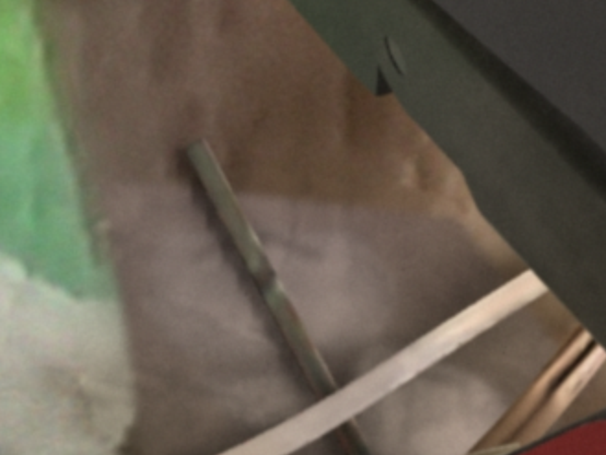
Of the spot at pixel 571,210 and the spot at pixel 566,415, the lower depth value goes to the spot at pixel 571,210.
The actual distance between the thin grey-green stick at 266,282 and the spot at pixel 522,50 is close to 22 cm.
The thin grey-green stick at 266,282 appears at a camera distance of 62 cm.
Seen from the camera, the spot at pixel 286,446 lies at a depth of 59 cm.
